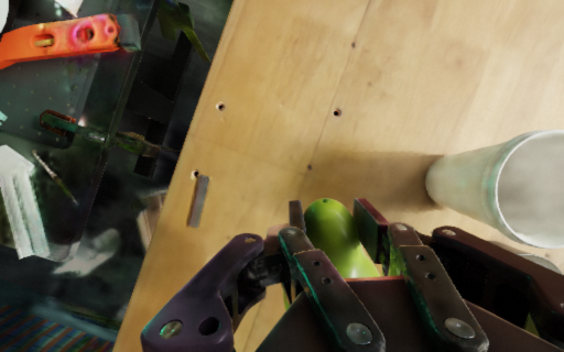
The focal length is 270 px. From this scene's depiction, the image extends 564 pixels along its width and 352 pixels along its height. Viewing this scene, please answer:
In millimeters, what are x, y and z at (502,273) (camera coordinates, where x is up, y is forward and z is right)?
(-34, 96, 78)

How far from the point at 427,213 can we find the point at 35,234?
533 mm

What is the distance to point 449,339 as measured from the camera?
64 millimetres

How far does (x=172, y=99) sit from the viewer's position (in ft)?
3.399

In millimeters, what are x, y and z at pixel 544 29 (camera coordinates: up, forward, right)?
(170, 315, 304)

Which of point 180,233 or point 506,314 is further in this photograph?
point 180,233

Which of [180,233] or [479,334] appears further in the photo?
[180,233]

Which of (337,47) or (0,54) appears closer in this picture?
(337,47)

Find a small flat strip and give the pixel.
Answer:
(203, 189)

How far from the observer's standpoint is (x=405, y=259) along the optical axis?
9.4 centimetres

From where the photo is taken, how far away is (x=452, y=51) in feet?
1.025

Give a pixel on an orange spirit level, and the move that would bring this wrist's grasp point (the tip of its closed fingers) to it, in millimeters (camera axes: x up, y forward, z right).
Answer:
(105, 29), offset (218, 191, -261)

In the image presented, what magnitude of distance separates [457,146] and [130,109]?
0.802 m

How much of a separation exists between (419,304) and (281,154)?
0.800 feet

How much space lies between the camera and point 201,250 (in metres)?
0.311

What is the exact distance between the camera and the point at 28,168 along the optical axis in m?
0.389

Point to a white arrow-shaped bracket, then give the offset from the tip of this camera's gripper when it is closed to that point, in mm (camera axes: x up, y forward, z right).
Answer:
[23,199], offset (-11, 222, -398)

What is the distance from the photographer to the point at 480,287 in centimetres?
11.0

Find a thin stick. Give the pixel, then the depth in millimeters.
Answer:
(56, 177), 389 millimeters

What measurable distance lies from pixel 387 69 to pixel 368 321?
0.305 m

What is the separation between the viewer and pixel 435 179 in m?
0.292
